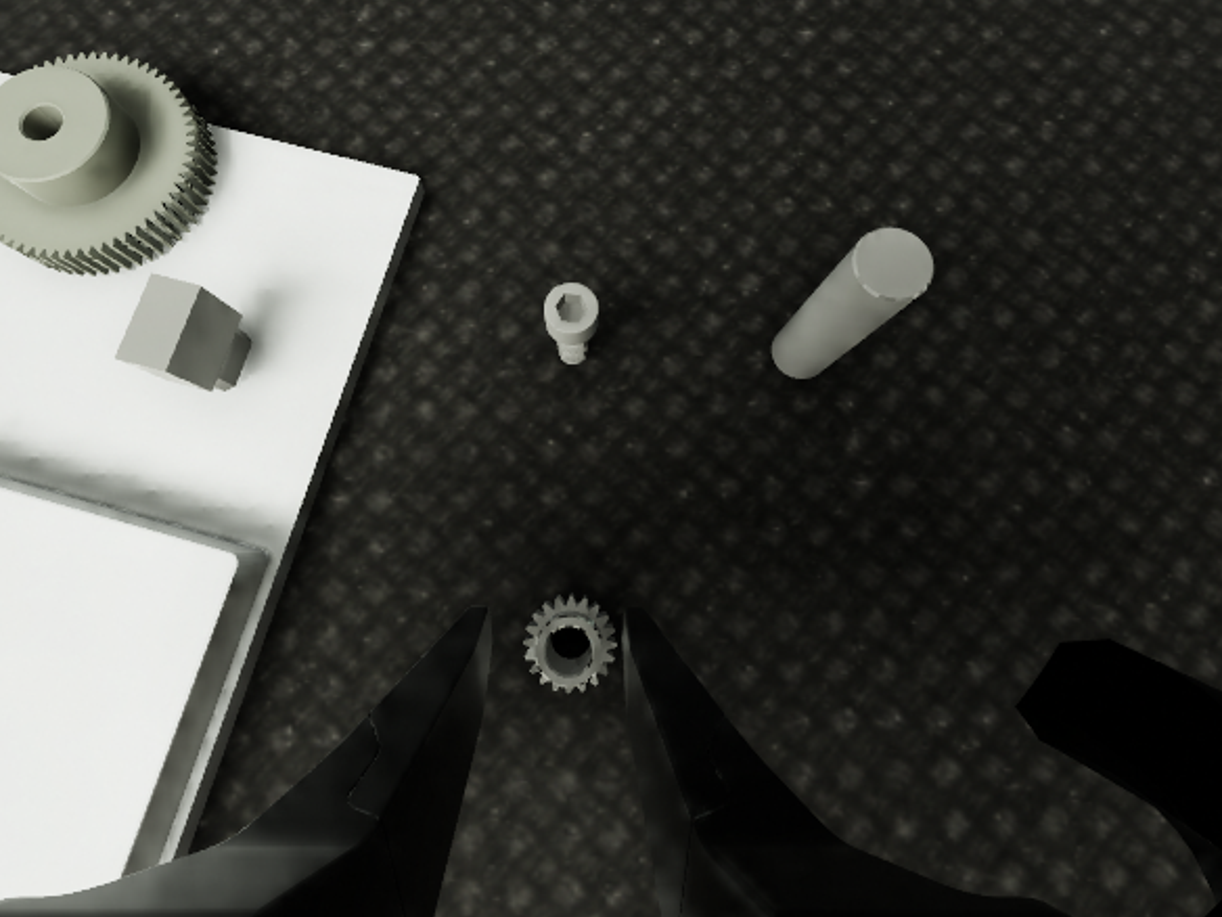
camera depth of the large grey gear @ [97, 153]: 5.6 inches
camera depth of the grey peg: 4.3 inches
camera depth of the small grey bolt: 5.3 inches
